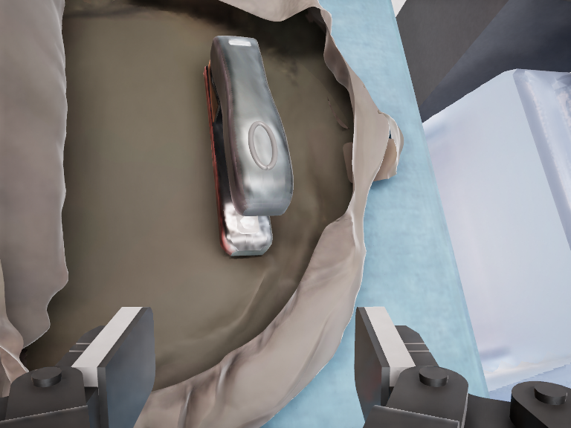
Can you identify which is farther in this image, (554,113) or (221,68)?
(554,113)

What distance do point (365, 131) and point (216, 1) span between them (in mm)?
129

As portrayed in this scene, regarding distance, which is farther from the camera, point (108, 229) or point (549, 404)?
point (108, 229)

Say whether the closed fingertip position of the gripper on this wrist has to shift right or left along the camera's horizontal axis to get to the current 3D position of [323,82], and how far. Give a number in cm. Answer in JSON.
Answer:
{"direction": "right", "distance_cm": 3.2}

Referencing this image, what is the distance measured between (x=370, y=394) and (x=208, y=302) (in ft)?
0.605

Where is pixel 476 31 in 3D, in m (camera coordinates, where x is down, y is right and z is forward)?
(-0.178, 0.186, 0.561)

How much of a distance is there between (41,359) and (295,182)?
0.167 meters

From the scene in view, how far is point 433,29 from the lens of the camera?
0.639 meters

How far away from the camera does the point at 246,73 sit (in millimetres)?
299

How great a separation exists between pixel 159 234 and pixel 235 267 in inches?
1.77

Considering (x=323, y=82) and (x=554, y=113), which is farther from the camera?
(x=554, y=113)

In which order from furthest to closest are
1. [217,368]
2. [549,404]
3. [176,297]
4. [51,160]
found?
[176,297] → [217,368] → [51,160] → [549,404]

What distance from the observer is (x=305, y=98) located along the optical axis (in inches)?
14.37

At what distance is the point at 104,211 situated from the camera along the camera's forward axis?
1.011 feet

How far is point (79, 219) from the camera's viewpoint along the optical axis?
0.303 meters

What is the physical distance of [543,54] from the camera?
59.5cm

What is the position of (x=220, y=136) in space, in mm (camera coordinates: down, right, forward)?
(-44, -37, 324)

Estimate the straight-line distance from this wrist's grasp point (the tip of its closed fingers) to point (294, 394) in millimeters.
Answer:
144

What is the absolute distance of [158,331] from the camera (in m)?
0.287

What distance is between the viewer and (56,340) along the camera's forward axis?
0.904 ft

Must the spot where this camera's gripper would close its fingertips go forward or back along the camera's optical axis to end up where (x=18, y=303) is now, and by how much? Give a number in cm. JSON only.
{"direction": "forward", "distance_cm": 7.6}

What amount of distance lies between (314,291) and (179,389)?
84 millimetres

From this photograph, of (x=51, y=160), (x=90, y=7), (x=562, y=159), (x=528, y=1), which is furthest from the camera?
(x=528, y=1)

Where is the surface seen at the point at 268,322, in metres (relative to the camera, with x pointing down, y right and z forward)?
(0.057, -0.009, 0.302)

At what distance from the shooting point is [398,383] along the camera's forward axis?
10.1cm

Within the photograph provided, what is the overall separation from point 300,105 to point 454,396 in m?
0.284

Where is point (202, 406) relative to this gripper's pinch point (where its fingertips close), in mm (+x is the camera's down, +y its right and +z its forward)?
(53, -29, 115)
